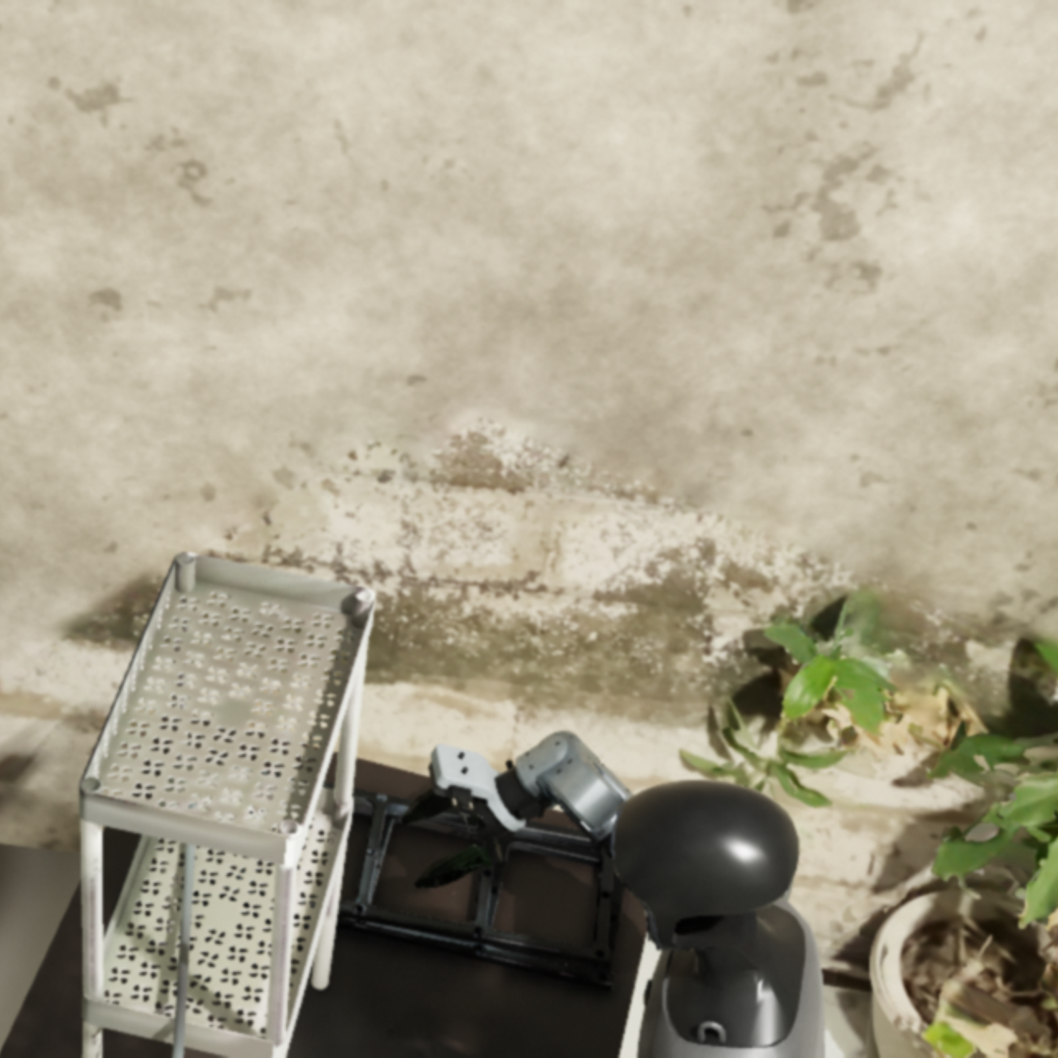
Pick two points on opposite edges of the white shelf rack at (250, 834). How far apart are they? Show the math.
Actual size ~ 41.8 cm
Opposite edges: (189, 1048), (241, 562)
Size in the image = sqrt((241 - 189)**2 + (1048 - 562)**2) = 489 px
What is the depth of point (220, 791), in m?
1.91
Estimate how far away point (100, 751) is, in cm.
191.7
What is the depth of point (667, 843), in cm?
182.5
